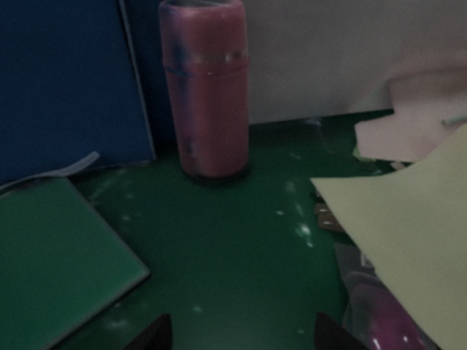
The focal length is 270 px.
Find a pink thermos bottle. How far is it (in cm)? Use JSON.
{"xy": [212, 153], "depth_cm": 25.0}
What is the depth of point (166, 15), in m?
0.186
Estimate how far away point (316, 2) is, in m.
0.270
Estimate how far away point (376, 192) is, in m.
0.248
